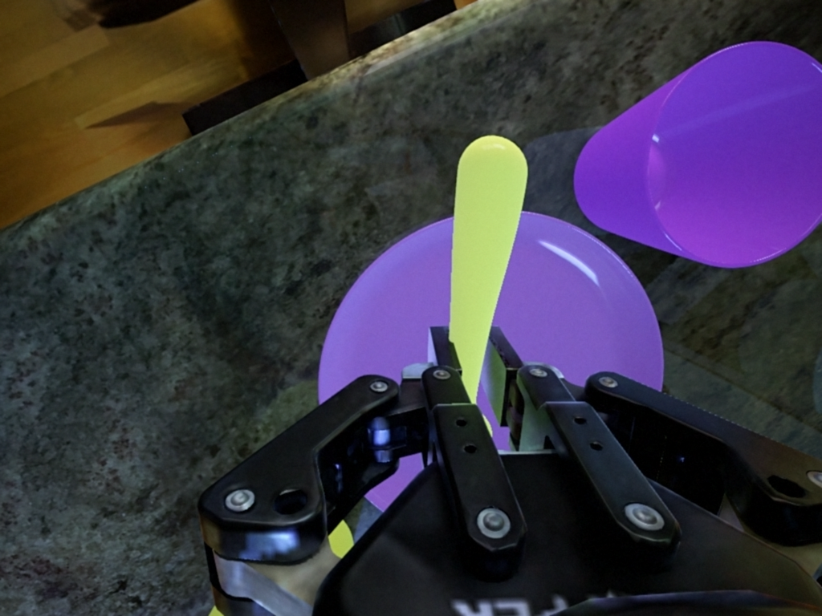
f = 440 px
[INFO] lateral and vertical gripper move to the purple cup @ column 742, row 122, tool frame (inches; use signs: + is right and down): (4.9, -3.3)
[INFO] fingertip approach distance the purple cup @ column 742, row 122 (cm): 4.0
